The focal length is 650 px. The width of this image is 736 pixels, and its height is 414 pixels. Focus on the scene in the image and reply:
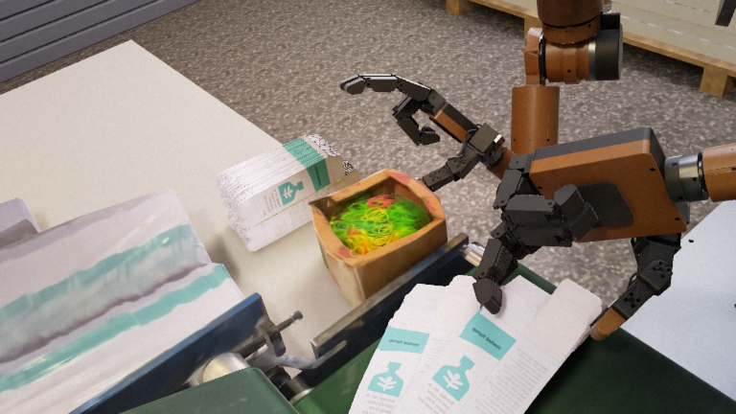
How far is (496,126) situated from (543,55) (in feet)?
3.727

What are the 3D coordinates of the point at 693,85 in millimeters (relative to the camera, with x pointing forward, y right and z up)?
(2288, 1153, 429)

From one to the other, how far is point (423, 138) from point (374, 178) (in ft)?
0.617

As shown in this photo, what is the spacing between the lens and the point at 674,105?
87.15 inches

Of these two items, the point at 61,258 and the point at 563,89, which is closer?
the point at 61,258

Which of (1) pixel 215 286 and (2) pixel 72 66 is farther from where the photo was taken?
(2) pixel 72 66

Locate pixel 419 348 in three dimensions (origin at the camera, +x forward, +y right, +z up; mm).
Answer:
(722, 57, -158)

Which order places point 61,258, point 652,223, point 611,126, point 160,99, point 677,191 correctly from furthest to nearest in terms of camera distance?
point 611,126
point 160,99
point 61,258
point 652,223
point 677,191

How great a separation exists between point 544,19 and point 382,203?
44.1cm

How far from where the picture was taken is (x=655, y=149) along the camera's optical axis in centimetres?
59.5

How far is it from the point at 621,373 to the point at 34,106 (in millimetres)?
1360

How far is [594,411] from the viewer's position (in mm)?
653

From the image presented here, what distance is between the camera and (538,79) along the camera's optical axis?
1.154 meters

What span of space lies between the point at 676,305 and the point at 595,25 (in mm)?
499

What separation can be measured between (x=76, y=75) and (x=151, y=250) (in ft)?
2.877

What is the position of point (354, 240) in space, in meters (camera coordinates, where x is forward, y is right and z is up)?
(0.877, -0.019, -0.045)

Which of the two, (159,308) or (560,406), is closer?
(560,406)

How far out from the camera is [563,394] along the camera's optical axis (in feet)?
2.204

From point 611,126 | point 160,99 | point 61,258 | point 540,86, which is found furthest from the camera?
point 611,126

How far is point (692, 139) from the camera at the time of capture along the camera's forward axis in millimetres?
2065

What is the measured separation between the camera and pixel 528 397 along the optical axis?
63.2cm

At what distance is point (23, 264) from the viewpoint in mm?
909

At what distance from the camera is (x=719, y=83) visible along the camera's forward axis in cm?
219.1
